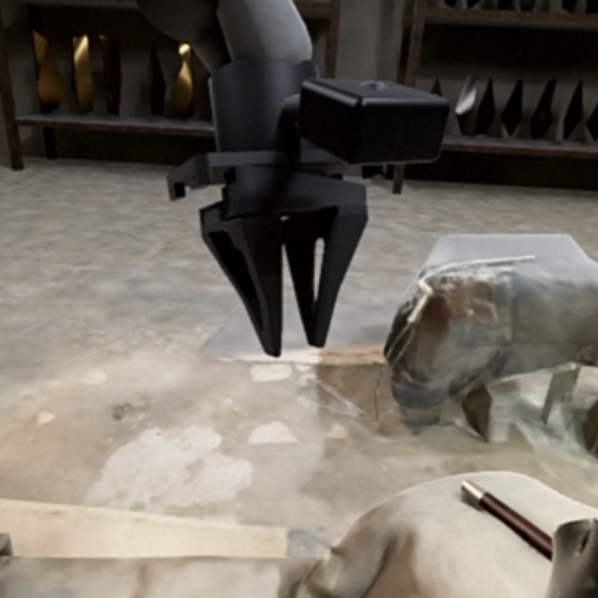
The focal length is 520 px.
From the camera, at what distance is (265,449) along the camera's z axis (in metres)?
0.79

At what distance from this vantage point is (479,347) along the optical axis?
75.6cm

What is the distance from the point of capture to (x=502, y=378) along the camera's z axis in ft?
2.54

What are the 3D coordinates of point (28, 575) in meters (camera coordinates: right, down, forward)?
(-0.143, 0.146, 0.272)

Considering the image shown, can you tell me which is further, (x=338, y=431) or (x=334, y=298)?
(x=338, y=431)

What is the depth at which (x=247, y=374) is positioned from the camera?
969 mm

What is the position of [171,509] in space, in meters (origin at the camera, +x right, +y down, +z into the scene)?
(-0.165, 0.272, 0.669)

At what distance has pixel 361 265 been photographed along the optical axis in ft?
5.09

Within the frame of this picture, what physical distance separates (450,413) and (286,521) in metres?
0.37

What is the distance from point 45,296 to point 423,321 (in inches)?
36.44

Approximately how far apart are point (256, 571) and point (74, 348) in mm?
846

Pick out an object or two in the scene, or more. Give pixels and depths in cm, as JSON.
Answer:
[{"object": "cloth covered stand", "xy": [470, 302], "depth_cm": 74.1}]

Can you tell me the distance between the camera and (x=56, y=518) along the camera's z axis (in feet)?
2.10

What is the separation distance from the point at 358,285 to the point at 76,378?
76.3 cm

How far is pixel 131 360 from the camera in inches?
38.96

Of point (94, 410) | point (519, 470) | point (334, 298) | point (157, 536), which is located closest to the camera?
point (334, 298)

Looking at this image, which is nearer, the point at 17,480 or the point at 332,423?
the point at 17,480

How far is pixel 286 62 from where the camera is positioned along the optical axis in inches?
9.42
